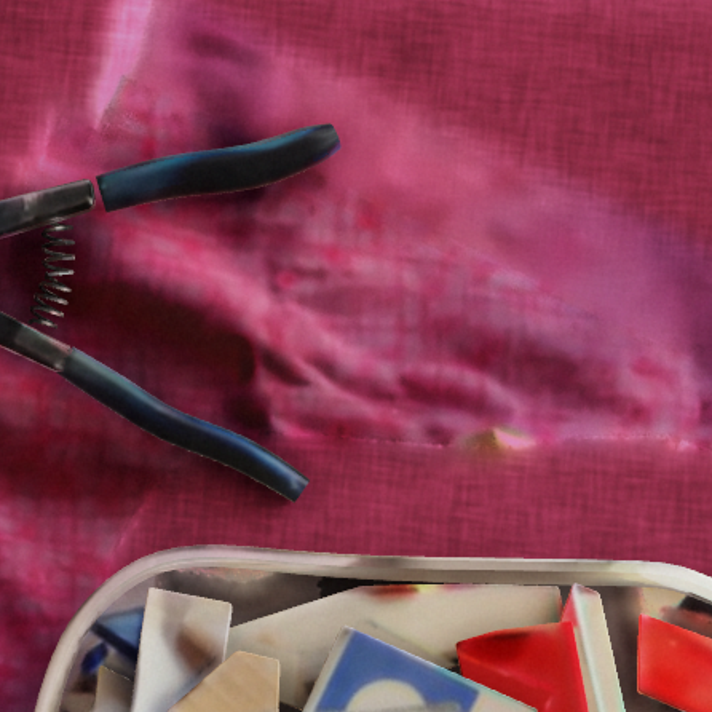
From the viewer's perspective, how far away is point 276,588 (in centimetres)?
84.9

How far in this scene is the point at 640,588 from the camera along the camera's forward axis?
2.798 ft

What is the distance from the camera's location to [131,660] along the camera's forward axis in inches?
33.24

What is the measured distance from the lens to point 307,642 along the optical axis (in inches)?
32.83

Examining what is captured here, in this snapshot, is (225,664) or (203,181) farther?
(203,181)

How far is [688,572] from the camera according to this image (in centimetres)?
84.4

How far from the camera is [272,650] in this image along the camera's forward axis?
2.734 ft

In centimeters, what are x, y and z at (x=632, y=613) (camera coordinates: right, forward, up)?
(9.2, 85.2, -8.6)

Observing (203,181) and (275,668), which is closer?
(275,668)

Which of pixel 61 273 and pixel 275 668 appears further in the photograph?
pixel 61 273

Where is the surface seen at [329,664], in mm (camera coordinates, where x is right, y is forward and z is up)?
(-8, 819, -99)

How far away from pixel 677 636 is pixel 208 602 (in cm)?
15.5

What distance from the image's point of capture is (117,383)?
0.886m

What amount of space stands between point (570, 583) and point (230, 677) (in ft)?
0.396

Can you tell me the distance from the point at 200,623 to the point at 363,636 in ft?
0.177

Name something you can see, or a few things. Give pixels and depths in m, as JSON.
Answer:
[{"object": "red tile scrap", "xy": [676, 682], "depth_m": 0.843}]

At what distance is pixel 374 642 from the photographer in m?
0.820

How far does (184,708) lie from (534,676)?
113 mm
